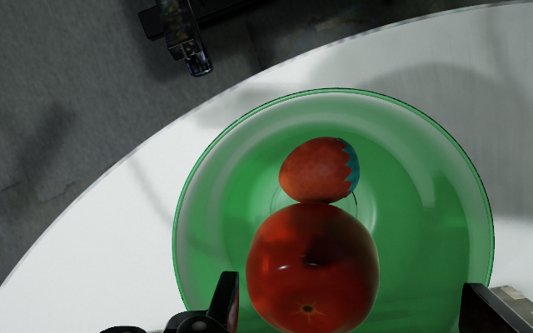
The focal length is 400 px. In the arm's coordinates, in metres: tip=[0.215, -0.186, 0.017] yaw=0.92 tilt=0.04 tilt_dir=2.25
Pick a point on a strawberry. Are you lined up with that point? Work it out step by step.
Strawberry: at (331, 168)
Where the gripper would land: (335, 261)
Offset right in the image: about 0.000 m
Offset up in the image: about 0.041 m
Image right, in the arm's axes = (cos(yaw), sin(yaw)) = (cos(0.92), sin(0.92)) = (0.606, 0.796)
Image up, in the arm's axes = (-sin(yaw), cos(yaw)) = (-0.796, 0.606)
Move = offset right * image right + offset up * image up = 0.000 * (0.606, 0.796) + 0.041 * (-0.796, 0.606) = (-0.033, 0.025) m
Target = tip + move = (0.215, -0.186) + (-0.033, 0.025) = (0.182, -0.161) m
Length of the move = sqrt((-0.033)^2 + 0.025^2) = 0.041 m
Lined up (within 0.02 m)? 0.041 >= 0.02, so no
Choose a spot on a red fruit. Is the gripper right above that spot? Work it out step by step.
Red fruit: at (321, 278)
Where the gripper would land: (335, 261)
Offset right in the image: about -0.006 m
Offset up in the image: about -0.008 m
Image right, in the arm's axes = (cos(yaw), sin(yaw)) = (cos(0.92), sin(0.92)) = (0.606, 0.796)
Image up, in the arm's axes = (-sin(yaw), cos(yaw)) = (-0.796, 0.606)
Move = offset right * image right + offset up * image up = -0.006 * (0.606, 0.796) + (-0.008) * (-0.796, 0.606) = (0.003, -0.010) m
Target = tip + move = (0.215, -0.186) + (0.003, -0.010) = (0.218, -0.196) m
Length of the move = sqrt(0.003^2 + (-0.010)^2) = 0.010 m
Lined up (within 0.02 m)? 0.010 < 0.02, so yes
